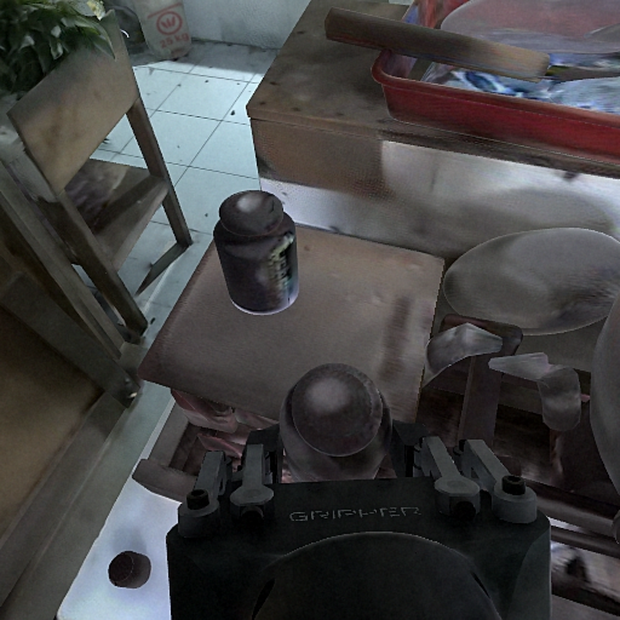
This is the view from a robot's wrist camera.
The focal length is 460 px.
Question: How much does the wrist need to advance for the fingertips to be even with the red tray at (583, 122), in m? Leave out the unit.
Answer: 0.185

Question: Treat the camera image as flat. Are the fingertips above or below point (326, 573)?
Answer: above

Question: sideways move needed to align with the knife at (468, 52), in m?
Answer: right by 0.147

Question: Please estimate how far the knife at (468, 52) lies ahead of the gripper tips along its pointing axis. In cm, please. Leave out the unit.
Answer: 24.3

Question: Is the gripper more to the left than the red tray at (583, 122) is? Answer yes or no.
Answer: yes

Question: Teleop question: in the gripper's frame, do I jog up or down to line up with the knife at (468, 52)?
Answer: up

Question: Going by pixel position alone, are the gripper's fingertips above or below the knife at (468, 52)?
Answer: below

